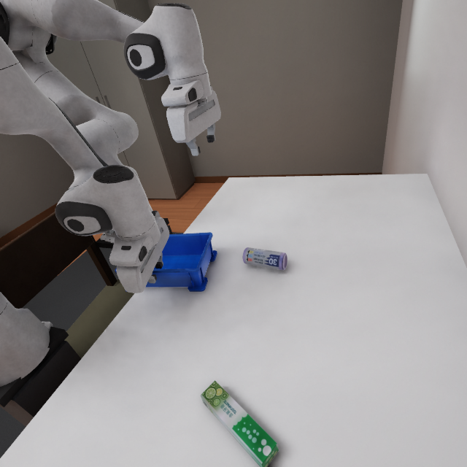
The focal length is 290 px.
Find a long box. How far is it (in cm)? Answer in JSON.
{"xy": [252, 438], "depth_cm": 42.3}
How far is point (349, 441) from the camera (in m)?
0.422
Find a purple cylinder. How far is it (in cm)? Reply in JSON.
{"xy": [263, 255], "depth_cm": 74.3}
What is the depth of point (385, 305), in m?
0.606
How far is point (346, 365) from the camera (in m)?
0.516
